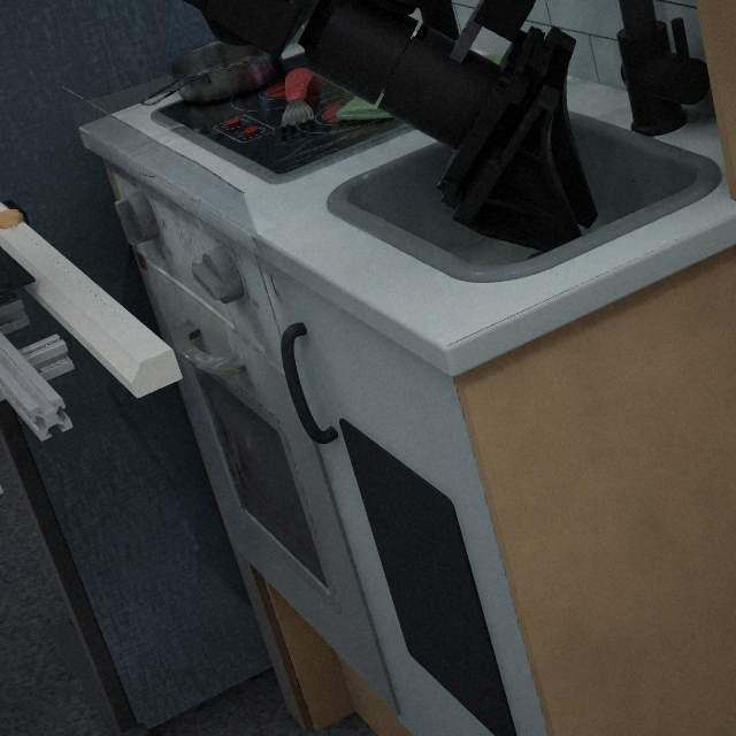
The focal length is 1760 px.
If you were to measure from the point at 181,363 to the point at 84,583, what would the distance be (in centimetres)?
29.9

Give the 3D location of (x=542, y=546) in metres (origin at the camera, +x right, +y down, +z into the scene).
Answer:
(0.100, 0.103, 1.009)

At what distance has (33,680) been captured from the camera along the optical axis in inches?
76.43

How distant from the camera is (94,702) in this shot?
6.047 ft

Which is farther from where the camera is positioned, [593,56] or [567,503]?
[593,56]

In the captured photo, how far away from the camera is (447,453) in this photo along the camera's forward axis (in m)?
1.020

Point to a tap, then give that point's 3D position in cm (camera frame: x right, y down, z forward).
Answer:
(695, 78), at (20.2, -17.9, 108.4)

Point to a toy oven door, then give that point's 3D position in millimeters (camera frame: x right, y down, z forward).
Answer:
(312, 538), at (-44, 135, 1387)

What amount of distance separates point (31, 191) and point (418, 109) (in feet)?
2.075

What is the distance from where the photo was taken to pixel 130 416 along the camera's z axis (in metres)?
1.680

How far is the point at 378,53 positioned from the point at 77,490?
777 mm

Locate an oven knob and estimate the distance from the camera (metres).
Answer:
(131, 215), 1.422 metres

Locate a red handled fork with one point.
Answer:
[292, 82]

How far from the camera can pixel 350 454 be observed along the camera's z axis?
1.190 m

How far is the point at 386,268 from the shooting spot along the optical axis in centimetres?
104.5

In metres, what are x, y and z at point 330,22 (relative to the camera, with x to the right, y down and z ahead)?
(-0.022, -0.200, 1.017)

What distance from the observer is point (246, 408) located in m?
1.403

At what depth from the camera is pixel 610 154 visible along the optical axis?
114.5cm

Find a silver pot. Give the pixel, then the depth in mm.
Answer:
(206, 68), 1506 mm

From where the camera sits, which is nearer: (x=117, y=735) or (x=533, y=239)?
(x=533, y=239)

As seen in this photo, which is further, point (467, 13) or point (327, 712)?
point (327, 712)

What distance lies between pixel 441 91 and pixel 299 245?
0.150 m
